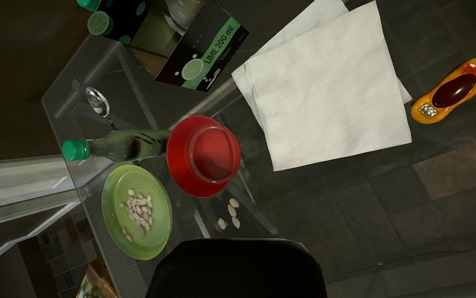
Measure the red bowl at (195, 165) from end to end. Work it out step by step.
Actual size ~ 11.7 cm
Opposite edges: (180, 187), (222, 124)
Size in pixels = sqrt((222 - 180)**2 + (187 - 124)**2) = 76 px
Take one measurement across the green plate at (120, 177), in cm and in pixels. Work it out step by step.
Actual size ~ 18.8 cm
Opposite edges: (122, 165), (152, 257)
Size in pixels = sqrt((152 - 122)**2 + (257 - 165)**2) = 97 px
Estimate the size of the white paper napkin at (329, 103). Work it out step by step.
Actual size ~ 16.4 cm
Opposite edges: (309, 31), (344, 156)
Size in pixels = sqrt((344 - 309)**2 + (156 - 31)**2) = 130 px
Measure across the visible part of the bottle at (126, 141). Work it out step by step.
Actual size ~ 4.7 cm
Opposite edges: (125, 129), (130, 162)
Size in pixels = sqrt((130 - 125)**2 + (162 - 129)**2) = 33 px
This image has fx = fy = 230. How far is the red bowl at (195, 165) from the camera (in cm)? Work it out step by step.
Distance from the camera = focal length * actual size / size in pixels = 230 * 11.7 / 76 = 35.4 cm
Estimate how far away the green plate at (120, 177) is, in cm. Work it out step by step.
Distance from the camera = focal length * actual size / size in pixels = 230 * 18.8 / 97 = 44.6 cm
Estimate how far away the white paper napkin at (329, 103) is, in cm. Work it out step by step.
Distance from the camera = focal length * actual size / size in pixels = 230 * 16.4 / 130 = 29.0 cm
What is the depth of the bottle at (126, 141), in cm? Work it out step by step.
Distance from the camera = focal length * actual size / size in pixels = 230 * 4.7 / 33 = 32.8 cm
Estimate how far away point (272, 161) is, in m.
0.326
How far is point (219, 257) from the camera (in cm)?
7.3
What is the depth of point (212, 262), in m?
0.071
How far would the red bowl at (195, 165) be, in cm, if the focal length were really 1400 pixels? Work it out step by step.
Distance from the camera = focal length * actual size / size in pixels = 1400 * 11.7 / 76 = 215.5 cm
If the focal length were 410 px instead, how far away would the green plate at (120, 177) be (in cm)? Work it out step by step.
Distance from the camera = focal length * actual size / size in pixels = 410 * 18.8 / 97 = 79.5 cm
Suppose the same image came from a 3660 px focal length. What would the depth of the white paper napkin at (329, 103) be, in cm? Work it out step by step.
Distance from the camera = focal length * actual size / size in pixels = 3660 * 16.4 / 130 = 461.7 cm
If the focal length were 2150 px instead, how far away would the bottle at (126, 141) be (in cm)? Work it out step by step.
Distance from the camera = focal length * actual size / size in pixels = 2150 * 4.7 / 33 = 306.2 cm
